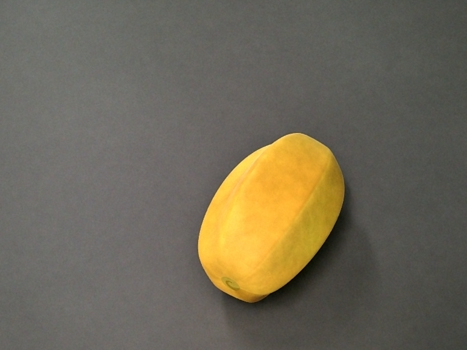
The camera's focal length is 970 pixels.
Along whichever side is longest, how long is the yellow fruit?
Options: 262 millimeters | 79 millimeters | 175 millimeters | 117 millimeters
79 millimeters

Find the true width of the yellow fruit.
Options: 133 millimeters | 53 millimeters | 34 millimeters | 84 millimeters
53 millimeters

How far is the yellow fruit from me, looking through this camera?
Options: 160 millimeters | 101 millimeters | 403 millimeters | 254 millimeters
403 millimeters

